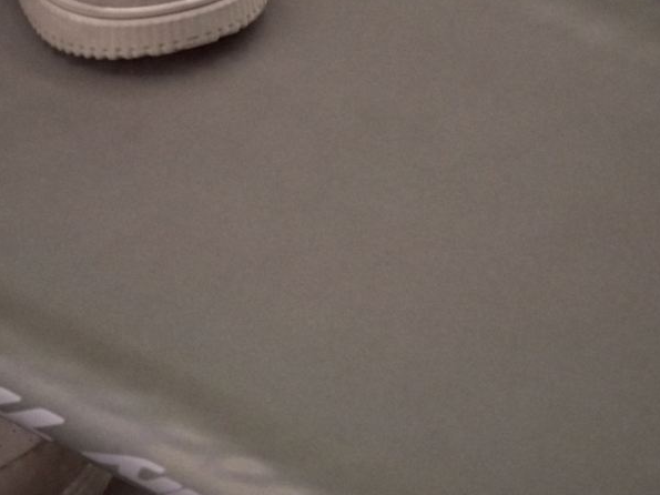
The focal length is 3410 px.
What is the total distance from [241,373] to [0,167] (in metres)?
0.120

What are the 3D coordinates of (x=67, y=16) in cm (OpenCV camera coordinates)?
(-7.7, -6.8, 99.8)

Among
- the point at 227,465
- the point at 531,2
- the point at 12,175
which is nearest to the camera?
the point at 227,465

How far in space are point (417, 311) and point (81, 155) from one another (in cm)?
12.0

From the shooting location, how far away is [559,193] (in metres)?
0.949

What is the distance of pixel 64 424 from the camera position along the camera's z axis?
0.860 meters

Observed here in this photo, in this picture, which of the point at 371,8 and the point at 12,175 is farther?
the point at 371,8

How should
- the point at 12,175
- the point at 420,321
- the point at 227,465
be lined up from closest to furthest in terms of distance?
the point at 227,465, the point at 420,321, the point at 12,175

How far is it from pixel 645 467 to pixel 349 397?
0.259 ft

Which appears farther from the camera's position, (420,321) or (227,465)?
(420,321)

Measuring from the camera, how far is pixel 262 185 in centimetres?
95.5

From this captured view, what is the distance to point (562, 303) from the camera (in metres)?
0.907

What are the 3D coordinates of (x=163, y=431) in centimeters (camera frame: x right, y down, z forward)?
(-4.2, 4.6, 85.9)

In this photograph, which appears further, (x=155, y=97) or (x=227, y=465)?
(x=155, y=97)

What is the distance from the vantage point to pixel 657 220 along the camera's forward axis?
36.91 inches

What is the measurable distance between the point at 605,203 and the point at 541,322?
0.189 ft

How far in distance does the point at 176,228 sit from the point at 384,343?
0.078 metres

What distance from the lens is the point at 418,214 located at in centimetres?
94.2

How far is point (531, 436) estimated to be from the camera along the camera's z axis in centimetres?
86.2

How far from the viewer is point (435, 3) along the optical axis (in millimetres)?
1029

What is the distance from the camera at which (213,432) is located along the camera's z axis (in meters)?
0.862

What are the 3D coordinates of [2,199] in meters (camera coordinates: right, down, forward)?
(-0.091, -0.013, 0.950)
